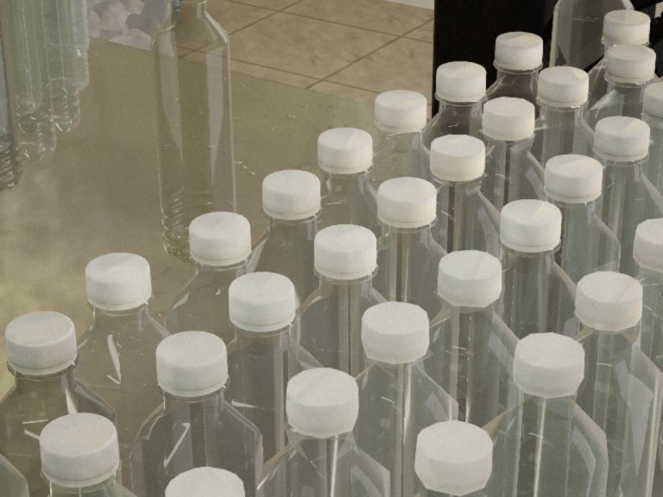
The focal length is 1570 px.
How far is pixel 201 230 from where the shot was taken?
2.455 feet

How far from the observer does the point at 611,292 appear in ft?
2.272

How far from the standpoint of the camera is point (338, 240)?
739 millimetres

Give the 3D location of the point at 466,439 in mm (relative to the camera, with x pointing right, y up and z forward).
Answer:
(51, -72, 594)

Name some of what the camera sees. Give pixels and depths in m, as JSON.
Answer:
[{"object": "uncapped clear bottle", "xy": [205, 49], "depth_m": 1.094}]

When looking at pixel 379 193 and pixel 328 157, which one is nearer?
pixel 379 193

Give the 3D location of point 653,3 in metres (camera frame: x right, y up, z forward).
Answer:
(0.242, 0.185, 1.178)

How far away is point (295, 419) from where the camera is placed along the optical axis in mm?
623

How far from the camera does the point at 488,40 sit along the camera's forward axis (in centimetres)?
144.6

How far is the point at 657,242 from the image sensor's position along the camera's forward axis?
734 mm

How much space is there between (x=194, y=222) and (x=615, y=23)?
1.220ft

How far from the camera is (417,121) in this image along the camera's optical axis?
88.5 centimetres

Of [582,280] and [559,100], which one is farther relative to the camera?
[559,100]

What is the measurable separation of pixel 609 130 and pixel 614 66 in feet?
0.369

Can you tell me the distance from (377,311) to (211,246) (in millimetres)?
104

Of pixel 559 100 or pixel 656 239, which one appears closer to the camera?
pixel 656 239

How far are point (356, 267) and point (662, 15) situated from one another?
0.480 m

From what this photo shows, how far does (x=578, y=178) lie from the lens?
2.620 feet
